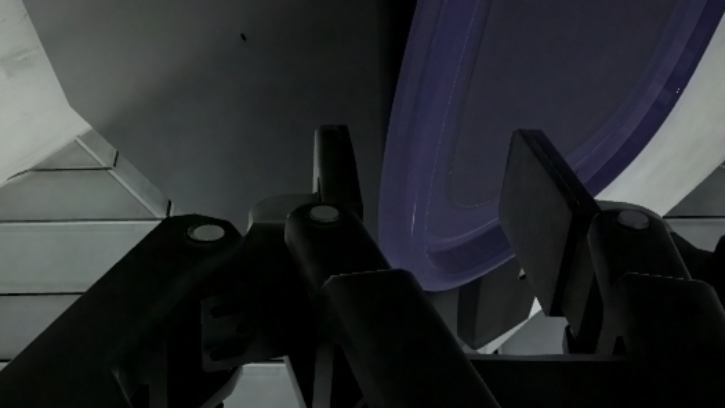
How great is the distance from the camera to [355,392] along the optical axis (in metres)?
0.11

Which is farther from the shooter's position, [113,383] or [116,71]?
[116,71]

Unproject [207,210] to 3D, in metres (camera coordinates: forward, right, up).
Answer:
(0.442, -0.084, -0.004)

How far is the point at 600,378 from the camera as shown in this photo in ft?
0.34

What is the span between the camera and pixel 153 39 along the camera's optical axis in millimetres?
345

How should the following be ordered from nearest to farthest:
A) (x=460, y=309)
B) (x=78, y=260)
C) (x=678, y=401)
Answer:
1. (x=678, y=401)
2. (x=460, y=309)
3. (x=78, y=260)

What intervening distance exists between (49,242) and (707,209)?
0.44 metres

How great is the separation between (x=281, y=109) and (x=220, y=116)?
5.8cm

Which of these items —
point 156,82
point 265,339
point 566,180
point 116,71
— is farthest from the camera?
point 116,71

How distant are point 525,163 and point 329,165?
4.1 cm

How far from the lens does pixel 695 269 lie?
132mm

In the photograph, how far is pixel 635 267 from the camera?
4.73 inches

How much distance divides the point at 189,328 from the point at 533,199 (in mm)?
72

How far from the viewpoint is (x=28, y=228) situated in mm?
551

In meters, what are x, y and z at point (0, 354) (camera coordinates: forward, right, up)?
(0.493, -0.221, -0.092)

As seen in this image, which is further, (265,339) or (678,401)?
(265,339)

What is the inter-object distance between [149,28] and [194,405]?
0.826 ft

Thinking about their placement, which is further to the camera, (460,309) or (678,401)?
(460,309)

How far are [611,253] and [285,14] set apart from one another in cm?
15.3

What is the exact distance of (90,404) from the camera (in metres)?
0.09

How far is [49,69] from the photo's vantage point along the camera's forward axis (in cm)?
55.0

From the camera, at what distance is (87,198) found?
56.6 cm

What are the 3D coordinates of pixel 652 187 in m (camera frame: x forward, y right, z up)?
(0.413, 0.141, 0.008)
